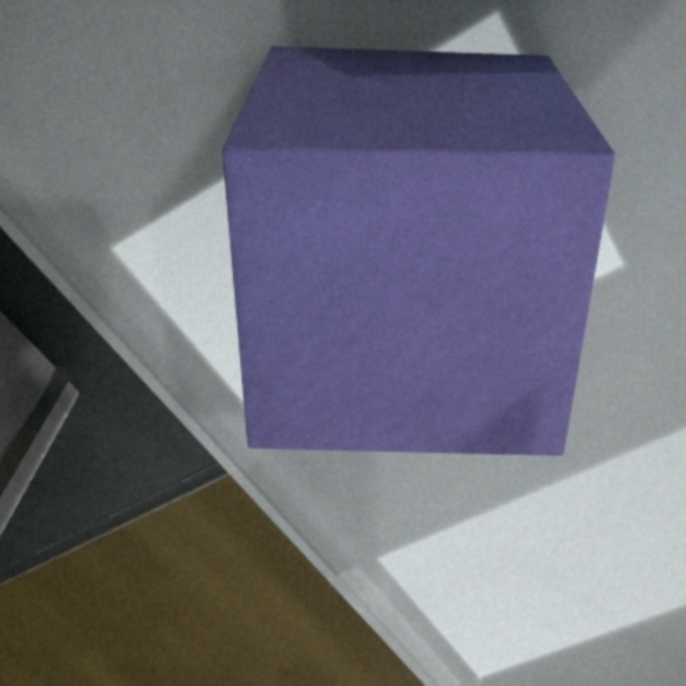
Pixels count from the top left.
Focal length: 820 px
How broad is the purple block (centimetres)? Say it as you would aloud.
six centimetres
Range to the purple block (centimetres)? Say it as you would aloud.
twelve centimetres
